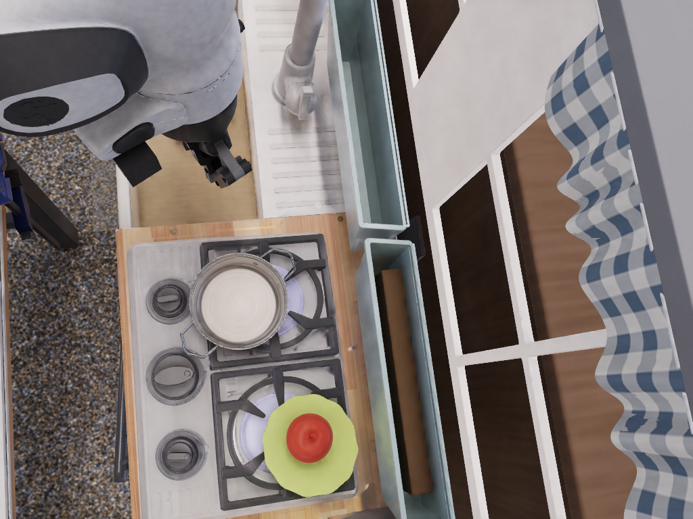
Check: the silver metal pot at (233, 294) nearer than 10 inches to camera?

No.

How far away does the stove knob at (176, 369) sit from the point where this was shot?

Approximately 24.6 inches.

Estimate how far from the lens the tap spout at (310, 28) is.

Approximately 23.9 inches.

Is the red apple at (301, 442) farther from the camera than the point at (231, 126)?

No.

Okay, the tap lever at (302, 105) versus the point at (465, 78): which one's closer to the camera?

The point at (465, 78).

Would the point at (70, 515) be farther from the viewpoint than the point at (485, 514)?

Yes.

